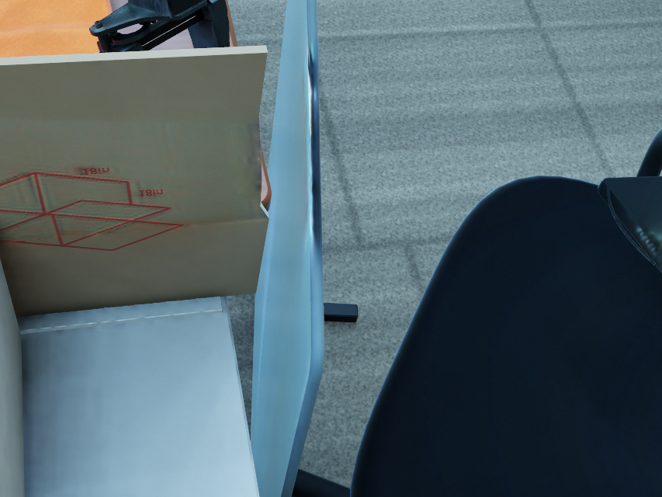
does pixel (411, 283) sit closer to the lens than pixel (140, 424) does
Options: No | Yes
No

Which is further into the scene, pixel (28, 116) or pixel (410, 23)?
Options: pixel (28, 116) | pixel (410, 23)
pixel (410, 23)

Need depth of pixel (263, 206) from the camera.
Options: 0.62 meters | 1.05 meters | 0.37 meters
0.62 meters

